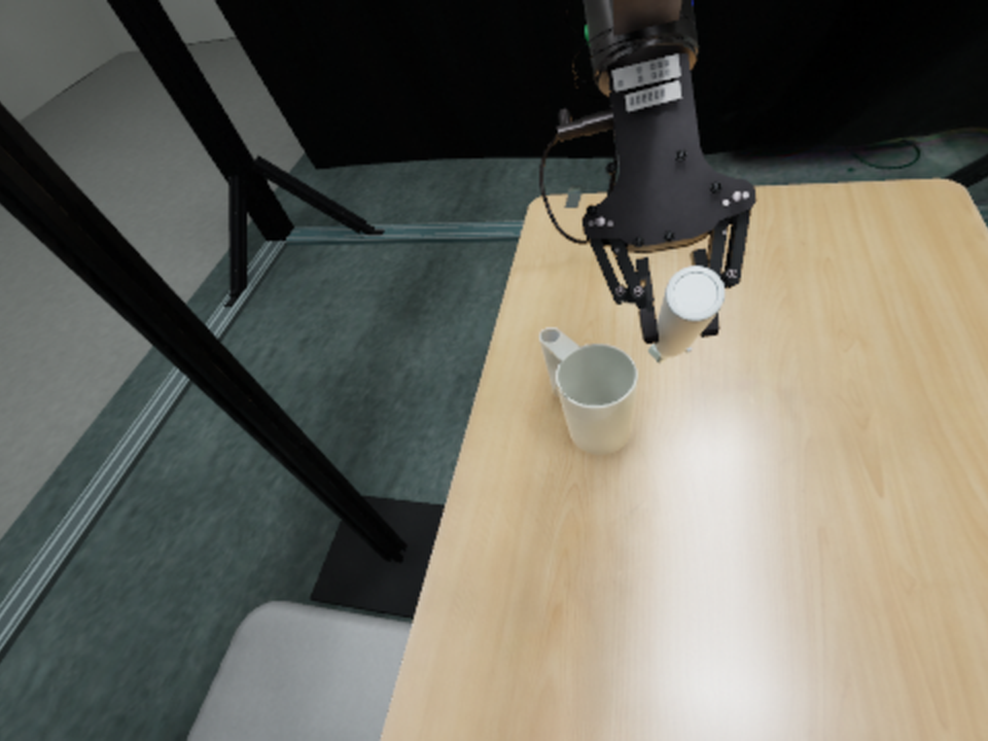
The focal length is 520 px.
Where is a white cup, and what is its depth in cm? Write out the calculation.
Position in the image: (595, 375)
Opposite edges: (585, 346), (613, 452)
Span in pixels = sqrt((613 - 585)**2 + (452 - 346)**2) = 110 px
Real span ~ 11.2 cm
Distance from the camera = focal length * real span / span in pixels = 520 * 11.2 / 110 = 52.9 cm
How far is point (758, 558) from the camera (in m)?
0.45
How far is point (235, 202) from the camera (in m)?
1.74
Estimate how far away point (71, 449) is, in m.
1.50
